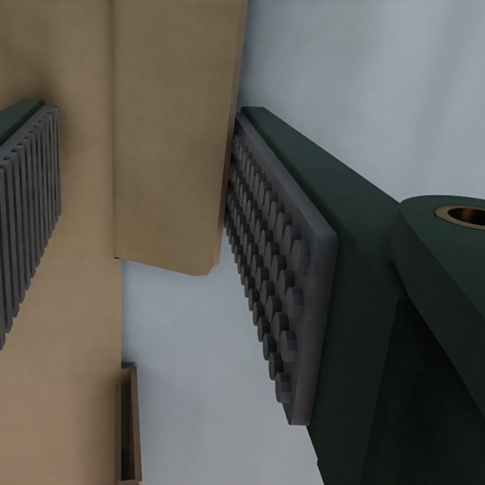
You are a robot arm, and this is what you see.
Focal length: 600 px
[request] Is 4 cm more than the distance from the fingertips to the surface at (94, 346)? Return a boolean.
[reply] False
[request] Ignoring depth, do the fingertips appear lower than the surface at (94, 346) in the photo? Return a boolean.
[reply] False
